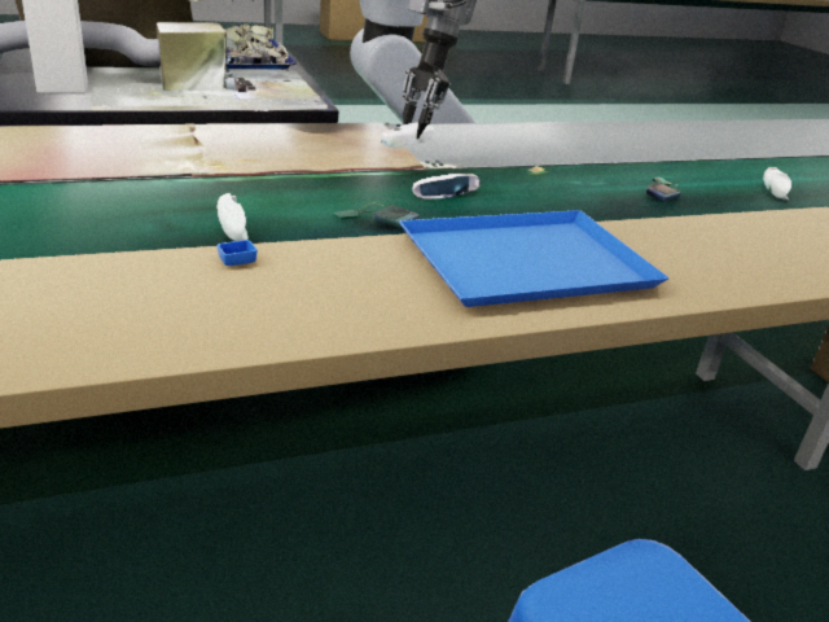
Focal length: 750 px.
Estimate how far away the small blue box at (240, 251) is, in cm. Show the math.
Real span ≈ 5.4 cm
Edge pixels: (219, 255), (257, 249)
Apparent span = √((257 − 219)² + (255 − 249)²) = 38 px
Distance from the camera = focal length × real span / apparent span = 750 × 5.4 / 38 = 106.6 cm
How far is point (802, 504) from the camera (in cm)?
175.7
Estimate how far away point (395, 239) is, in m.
1.191
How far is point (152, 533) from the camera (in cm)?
150.7
